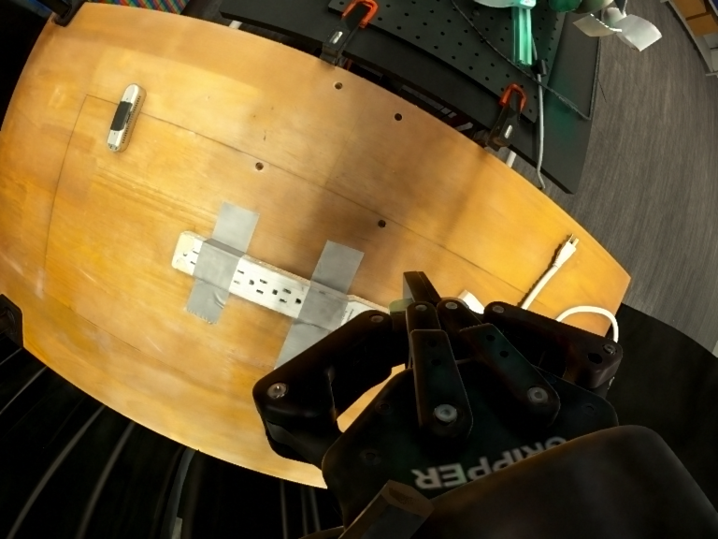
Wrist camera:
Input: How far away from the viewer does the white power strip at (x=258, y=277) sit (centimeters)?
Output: 32.9
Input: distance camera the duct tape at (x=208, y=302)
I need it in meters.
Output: 0.354
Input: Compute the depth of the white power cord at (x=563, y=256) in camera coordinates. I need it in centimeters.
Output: 39.1
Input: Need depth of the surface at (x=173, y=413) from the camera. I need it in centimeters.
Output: 38.2
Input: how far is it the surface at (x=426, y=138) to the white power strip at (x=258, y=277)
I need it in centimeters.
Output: 25.6
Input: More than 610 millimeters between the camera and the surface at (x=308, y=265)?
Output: No
